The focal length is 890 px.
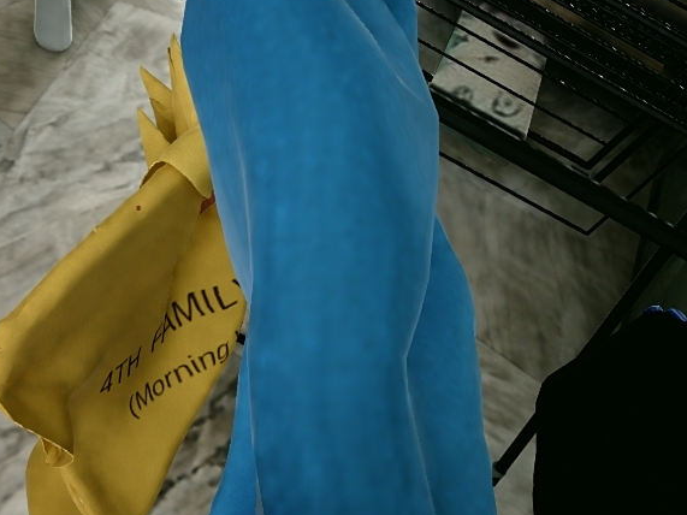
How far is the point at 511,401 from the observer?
1544 millimetres

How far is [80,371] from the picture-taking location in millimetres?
626

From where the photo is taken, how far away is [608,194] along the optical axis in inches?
22.50

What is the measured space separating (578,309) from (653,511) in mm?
1191

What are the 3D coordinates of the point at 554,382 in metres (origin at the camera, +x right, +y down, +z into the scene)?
(0.193, 0.114, 0.817)

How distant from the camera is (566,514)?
0.710 metres

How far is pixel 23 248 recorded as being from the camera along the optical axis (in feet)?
4.561

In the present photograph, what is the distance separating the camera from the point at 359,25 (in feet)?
0.387

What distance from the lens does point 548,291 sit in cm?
174.1

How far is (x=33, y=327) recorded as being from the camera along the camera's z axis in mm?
553

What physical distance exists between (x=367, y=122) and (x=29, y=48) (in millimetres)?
1697

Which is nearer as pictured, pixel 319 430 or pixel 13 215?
pixel 319 430

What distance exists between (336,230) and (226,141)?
32 millimetres

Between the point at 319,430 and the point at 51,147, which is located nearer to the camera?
the point at 319,430

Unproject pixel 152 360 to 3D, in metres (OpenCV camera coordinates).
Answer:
(-0.165, 0.089, 0.768)

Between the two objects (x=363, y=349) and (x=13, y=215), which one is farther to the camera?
(x=13, y=215)

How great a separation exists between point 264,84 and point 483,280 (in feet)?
5.291
